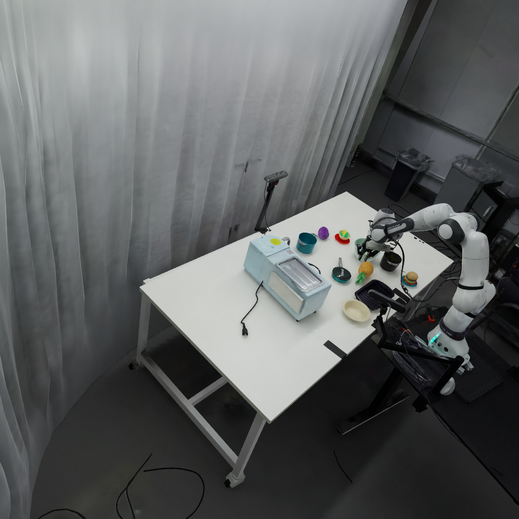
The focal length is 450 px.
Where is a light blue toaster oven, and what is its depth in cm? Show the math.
Pixel: (263, 247)
Endpoints: (252, 240), (320, 307)
Apparent size = sqrt((320 - 252)^2 + (307 - 240)^2) = 95 px
Real size: about 49.8 cm
Depth = focal length * real size / apparent size = 450 * 49.8 / 95 = 235.9 cm
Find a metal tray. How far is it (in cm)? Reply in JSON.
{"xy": [303, 273], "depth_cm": 227.7}
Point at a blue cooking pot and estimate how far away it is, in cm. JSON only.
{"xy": [308, 239], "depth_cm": 277.4}
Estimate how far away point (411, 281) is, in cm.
268.8
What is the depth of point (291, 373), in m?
2.042
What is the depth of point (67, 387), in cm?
235.8
